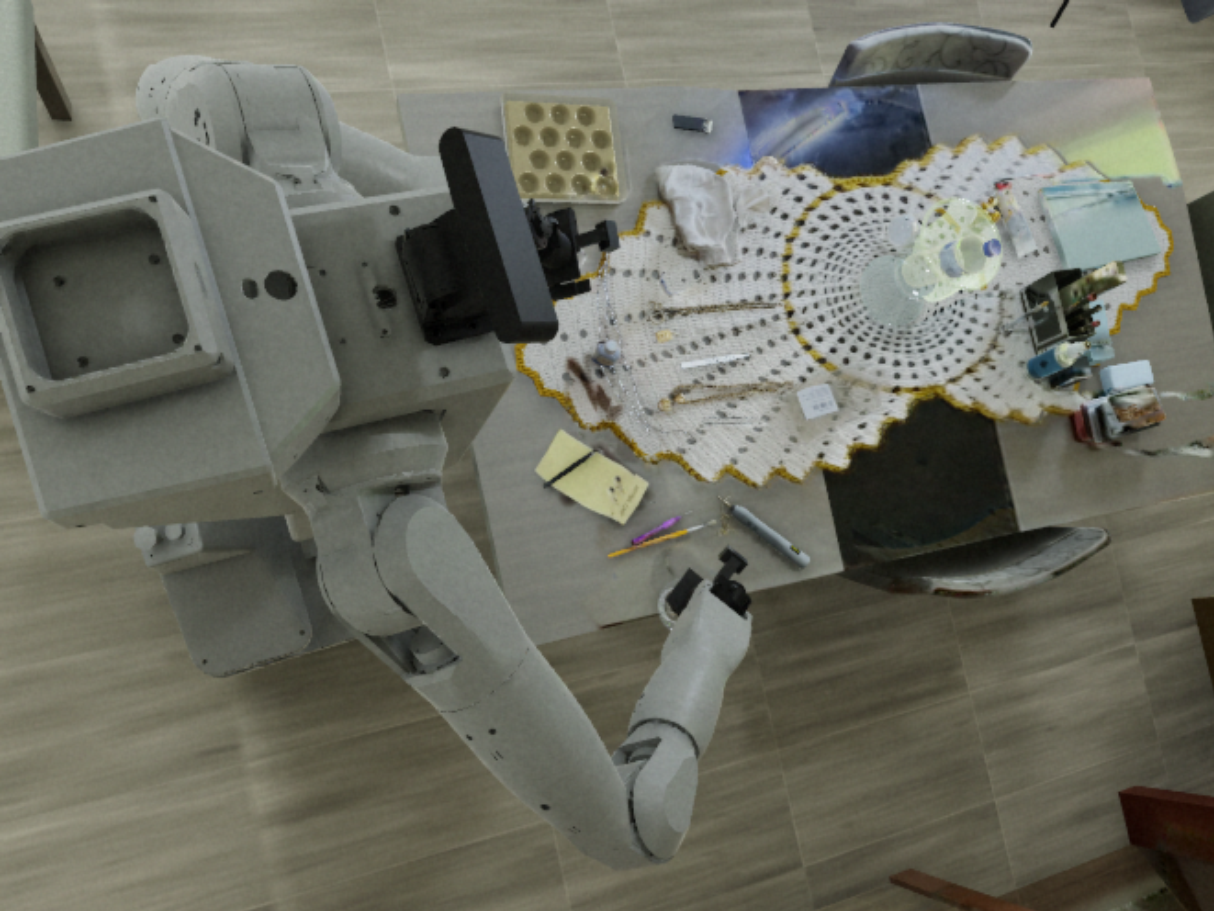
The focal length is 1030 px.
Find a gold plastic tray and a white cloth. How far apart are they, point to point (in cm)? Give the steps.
Gold plastic tray: pixel (548, 155), depth ≈ 182.8 cm
White cloth: pixel (708, 226), depth ≈ 189.9 cm
Offset in the image plane ≈ 30.2 cm
Depth offset = 189.9 - 182.8 = 7.1 cm
Straight-line distance = sqrt(offset in the image plane^2 + depth offset^2) = sqrt(30.2^2 + 7.1^2) = 31.0 cm
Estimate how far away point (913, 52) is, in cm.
213.6
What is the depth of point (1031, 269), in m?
2.187
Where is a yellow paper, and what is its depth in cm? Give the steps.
Pixel: (605, 480)
Edges: (574, 470), (638, 505)
Span in pixels = sqrt((638 - 574)^2 + (505 - 470)^2) = 73 px
Real span ≈ 12.7 cm
Distance = focal length * real span / span in pixels = 1030 * 12.7 / 73 = 179.2 cm
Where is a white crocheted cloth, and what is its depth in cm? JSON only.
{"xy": [592, 399], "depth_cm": 181.6}
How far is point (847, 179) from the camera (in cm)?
205.6
